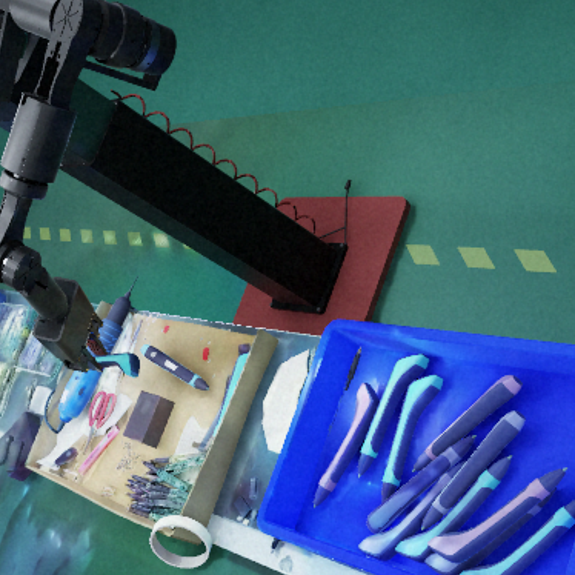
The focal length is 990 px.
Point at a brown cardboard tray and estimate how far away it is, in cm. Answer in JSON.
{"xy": [205, 494], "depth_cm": 142.8}
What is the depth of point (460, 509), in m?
1.12
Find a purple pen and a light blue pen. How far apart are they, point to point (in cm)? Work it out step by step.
Purple pen: pixel (500, 440), depth ≈ 111.7 cm
Light blue pen: pixel (418, 395), depth ≈ 122.8 cm
Gap across the image ≈ 8.3 cm
Depth gap = 122.8 - 111.7 = 11.1 cm
Total distance = √(gap across the image² + depth gap²) = √(8.3² + 11.1²) = 13.9 cm
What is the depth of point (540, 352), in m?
1.08
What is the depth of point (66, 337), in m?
1.41
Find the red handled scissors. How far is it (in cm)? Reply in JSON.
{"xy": [105, 400], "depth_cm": 172.1}
